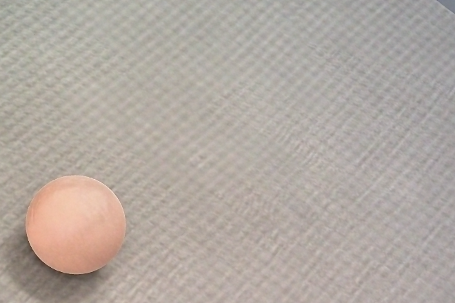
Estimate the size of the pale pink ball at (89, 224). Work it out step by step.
True size ≈ 6.1 cm
Edge pixels: (25, 224), (125, 224)
Size in the image = 125 - 25 = 100 px
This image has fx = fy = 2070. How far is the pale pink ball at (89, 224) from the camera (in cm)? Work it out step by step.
Distance from the camera = focal length · true size / size in the image = 2070 · 6.1 / 100 = 126.3 cm
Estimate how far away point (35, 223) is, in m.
1.267
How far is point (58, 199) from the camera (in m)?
1.262
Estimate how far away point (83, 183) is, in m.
1.270
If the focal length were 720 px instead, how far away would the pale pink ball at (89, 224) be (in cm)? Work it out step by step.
Distance from the camera = focal length · true size / size in the image = 720 · 6.1 / 100 = 43.9 cm
